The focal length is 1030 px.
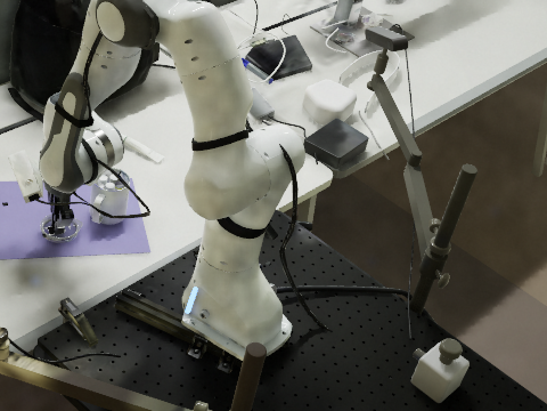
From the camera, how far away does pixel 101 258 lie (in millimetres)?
2233

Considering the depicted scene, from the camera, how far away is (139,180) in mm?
2460

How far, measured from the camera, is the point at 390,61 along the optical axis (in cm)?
308.8

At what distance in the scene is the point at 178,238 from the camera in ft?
7.645

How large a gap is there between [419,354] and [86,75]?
2.682ft

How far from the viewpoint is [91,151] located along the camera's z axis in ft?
6.460

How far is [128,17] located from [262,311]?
59.2 cm

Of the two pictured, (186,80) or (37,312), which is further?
(37,312)

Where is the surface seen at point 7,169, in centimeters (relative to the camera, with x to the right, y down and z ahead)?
(-62.6, -8.4, 240.1)

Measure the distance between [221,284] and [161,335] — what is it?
0.169m

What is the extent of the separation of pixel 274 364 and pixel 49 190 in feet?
2.003

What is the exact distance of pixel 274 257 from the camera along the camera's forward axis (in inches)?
85.53

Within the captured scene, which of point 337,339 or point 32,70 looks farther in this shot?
point 32,70

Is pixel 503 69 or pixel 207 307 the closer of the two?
pixel 207 307

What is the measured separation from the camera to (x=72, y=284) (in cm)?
215.5

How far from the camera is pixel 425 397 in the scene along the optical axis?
6.396 feet

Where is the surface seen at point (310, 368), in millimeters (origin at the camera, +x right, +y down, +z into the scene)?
(70, 309, 1952)
